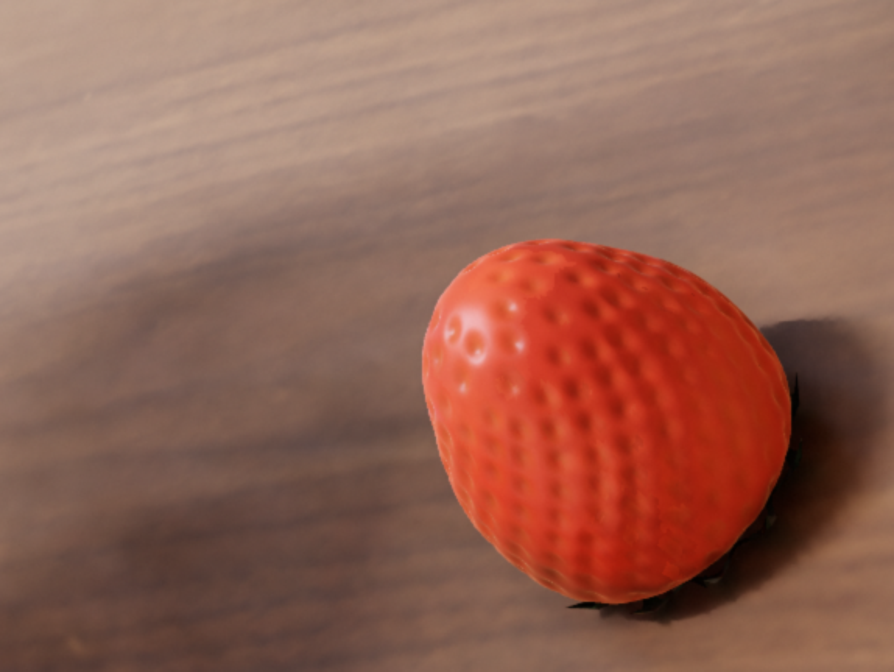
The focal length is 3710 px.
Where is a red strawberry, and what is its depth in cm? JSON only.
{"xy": [595, 434], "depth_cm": 43.7}
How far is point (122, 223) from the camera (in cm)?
59.2
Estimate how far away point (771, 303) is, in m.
0.478
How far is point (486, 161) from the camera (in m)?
0.537
